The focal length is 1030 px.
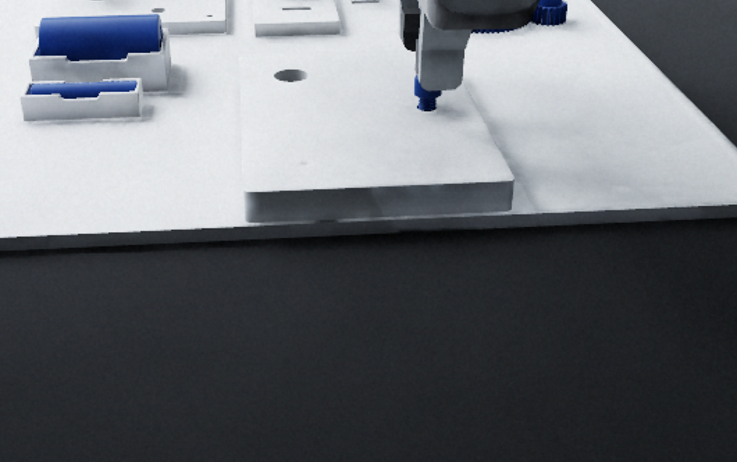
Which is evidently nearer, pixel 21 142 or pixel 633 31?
pixel 21 142

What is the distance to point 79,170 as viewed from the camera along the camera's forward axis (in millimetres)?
436

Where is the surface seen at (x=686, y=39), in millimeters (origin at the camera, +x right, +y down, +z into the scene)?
(185, -111, 607)

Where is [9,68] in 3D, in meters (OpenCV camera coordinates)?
(-0.190, -0.086, 0.538)

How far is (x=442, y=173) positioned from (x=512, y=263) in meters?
0.047

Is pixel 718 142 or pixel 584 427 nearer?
pixel 584 427

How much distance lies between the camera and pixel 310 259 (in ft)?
1.274

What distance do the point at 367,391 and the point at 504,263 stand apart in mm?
93

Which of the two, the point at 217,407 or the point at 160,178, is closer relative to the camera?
the point at 217,407

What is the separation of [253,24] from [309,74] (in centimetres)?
12.2

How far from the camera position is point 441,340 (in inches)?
13.57

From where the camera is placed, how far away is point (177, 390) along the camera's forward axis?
0.319 m

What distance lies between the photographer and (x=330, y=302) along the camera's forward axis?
1.191 ft

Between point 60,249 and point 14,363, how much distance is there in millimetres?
72

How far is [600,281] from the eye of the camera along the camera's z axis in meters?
0.378

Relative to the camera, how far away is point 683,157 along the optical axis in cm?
45.4

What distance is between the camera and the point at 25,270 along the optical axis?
37.8cm
